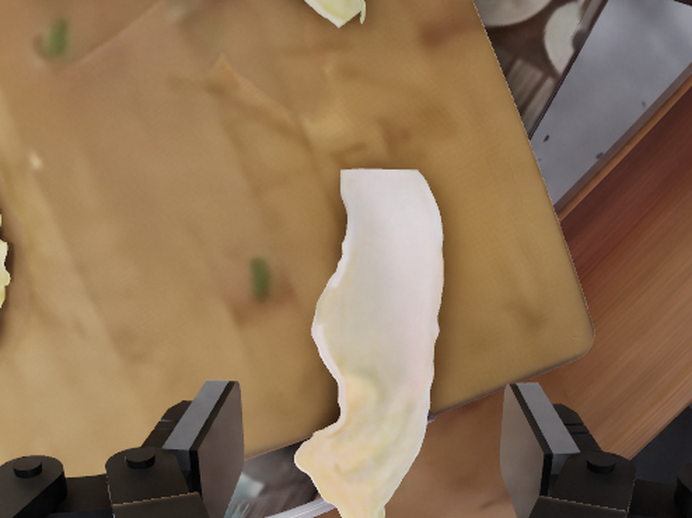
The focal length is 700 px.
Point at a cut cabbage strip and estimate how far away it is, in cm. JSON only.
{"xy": [392, 283], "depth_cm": 21.1}
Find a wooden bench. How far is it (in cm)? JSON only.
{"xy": [674, 301], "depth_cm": 52.2}
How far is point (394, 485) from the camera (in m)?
0.235
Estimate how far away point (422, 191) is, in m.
0.210
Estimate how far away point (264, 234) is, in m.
0.219
